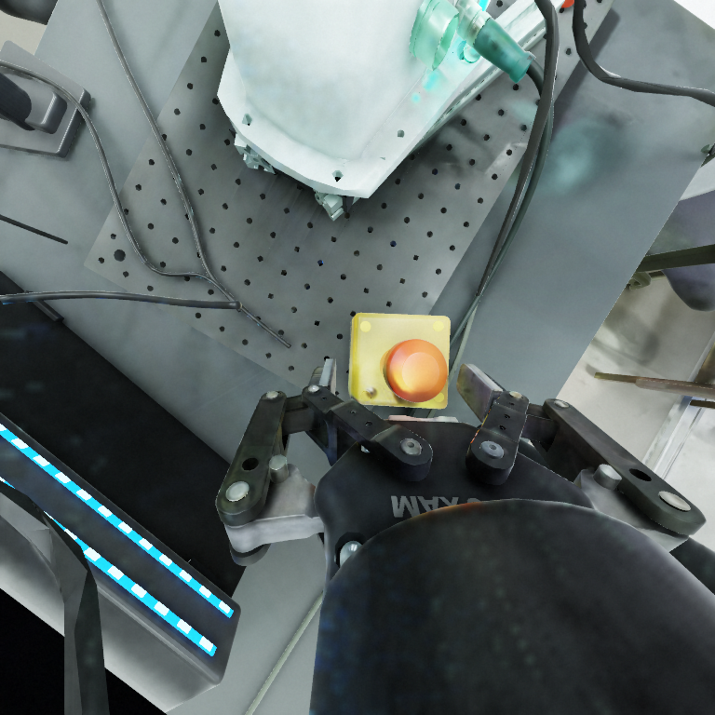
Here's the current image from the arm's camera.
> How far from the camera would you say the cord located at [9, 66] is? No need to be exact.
About 19 cm.
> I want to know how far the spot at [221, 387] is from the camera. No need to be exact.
About 23 cm.
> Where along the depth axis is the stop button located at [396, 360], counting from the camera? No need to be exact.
About 14 cm.
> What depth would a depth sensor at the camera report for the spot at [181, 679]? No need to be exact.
About 12 cm.
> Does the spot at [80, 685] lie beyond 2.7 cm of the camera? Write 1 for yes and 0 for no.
1
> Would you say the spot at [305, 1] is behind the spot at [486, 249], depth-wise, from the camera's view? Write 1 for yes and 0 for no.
0
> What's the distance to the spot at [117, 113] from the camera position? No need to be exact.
About 21 cm.
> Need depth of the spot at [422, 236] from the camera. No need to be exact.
About 22 cm.
